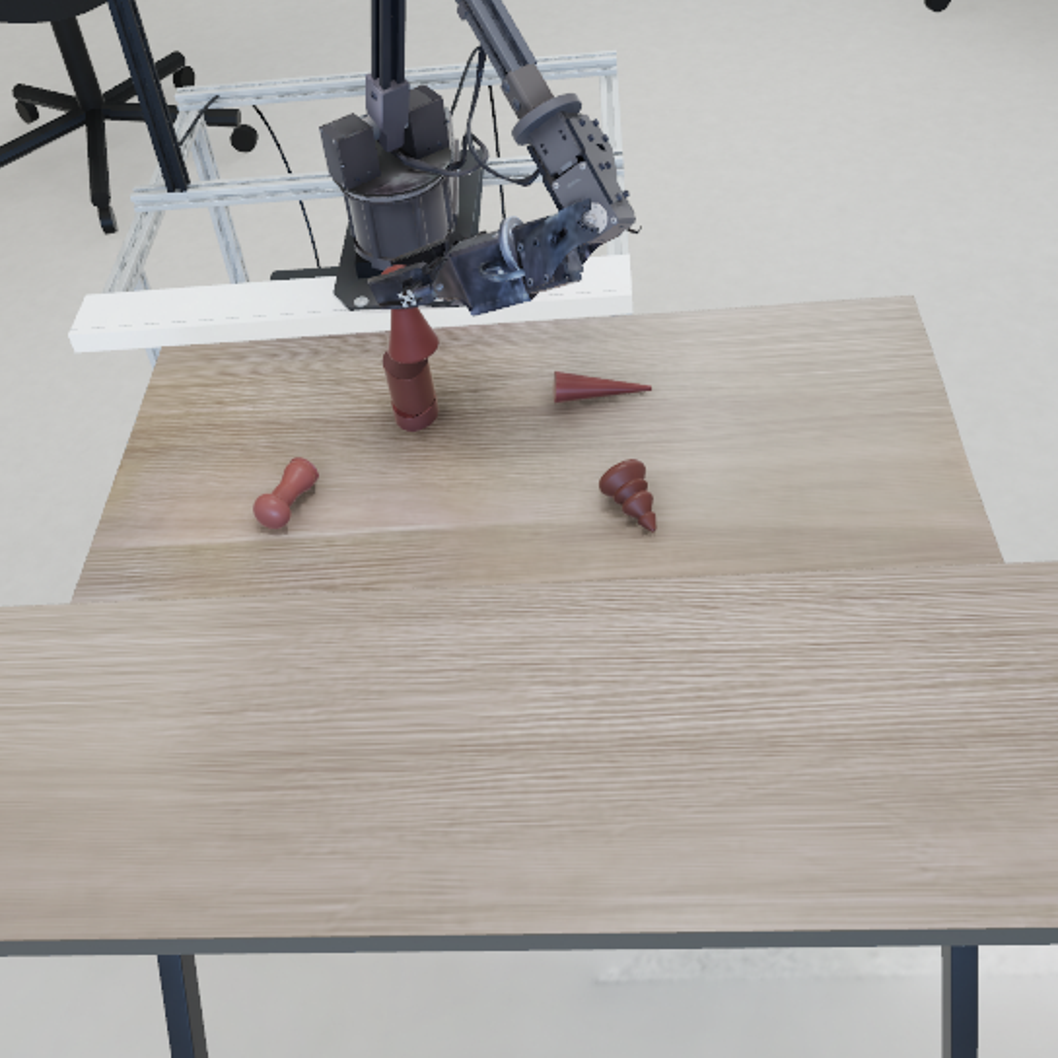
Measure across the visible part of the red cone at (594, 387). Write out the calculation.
Actual size ~ 7.8 cm
Edge pixels: (552, 387), (651, 387)
Size in the image = 651 - 552 = 99 px
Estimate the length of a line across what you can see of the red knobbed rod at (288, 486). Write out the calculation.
Actual size ~ 6.0 cm
Edge pixels: (262, 524), (307, 459)
Size in the image = sqrt((307 - 262)**2 + (524 - 459)**2) = 79 px
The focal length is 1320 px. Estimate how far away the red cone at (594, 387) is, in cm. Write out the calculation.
Distance from the camera = focal length * actual size / size in the image = 1320 * 7.8 / 99 = 104.0 cm
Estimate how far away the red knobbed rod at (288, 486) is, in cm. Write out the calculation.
Distance from the camera = focal length * actual size / size in the image = 1320 * 6.0 / 79 = 100.3 cm
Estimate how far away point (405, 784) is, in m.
0.633
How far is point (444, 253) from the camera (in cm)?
91.4
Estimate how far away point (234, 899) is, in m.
0.599
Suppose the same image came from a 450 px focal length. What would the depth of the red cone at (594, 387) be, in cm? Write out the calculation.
Distance from the camera = focal length * actual size / size in the image = 450 * 7.8 / 99 = 35.5 cm
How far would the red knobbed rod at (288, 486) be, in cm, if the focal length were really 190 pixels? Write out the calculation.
Distance from the camera = focal length * actual size / size in the image = 190 * 6.0 / 79 = 14.4 cm
